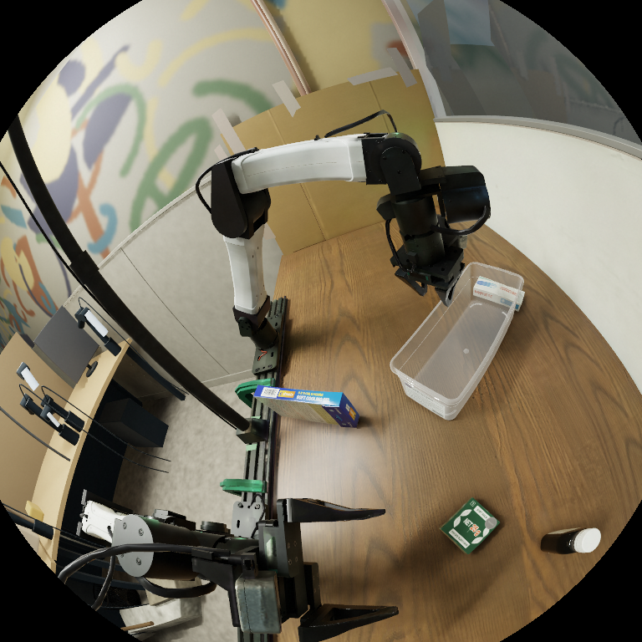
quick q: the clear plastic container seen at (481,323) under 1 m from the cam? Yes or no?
yes
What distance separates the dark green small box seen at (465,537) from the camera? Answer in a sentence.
The dark green small box seen at (465,537) sits 0.210 m from the camera.
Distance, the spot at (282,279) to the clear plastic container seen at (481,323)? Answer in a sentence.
Measured point to point, the spot at (282,279) and the clear plastic container seen at (481,323) are 0.696 m apart.
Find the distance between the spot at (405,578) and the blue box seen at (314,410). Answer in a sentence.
A string stretched from the spot at (405,578) to the blue box seen at (314,410) would measure 0.320 m.
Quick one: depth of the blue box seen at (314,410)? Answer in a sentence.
The blue box seen at (314,410) sits 0.409 m from the camera.
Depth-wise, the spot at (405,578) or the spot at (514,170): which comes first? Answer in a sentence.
Measured from the camera, the closer of the spot at (405,578) and the spot at (514,170) is the spot at (405,578).
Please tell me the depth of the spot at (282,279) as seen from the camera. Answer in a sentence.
The spot at (282,279) appears at a camera distance of 0.938 m.
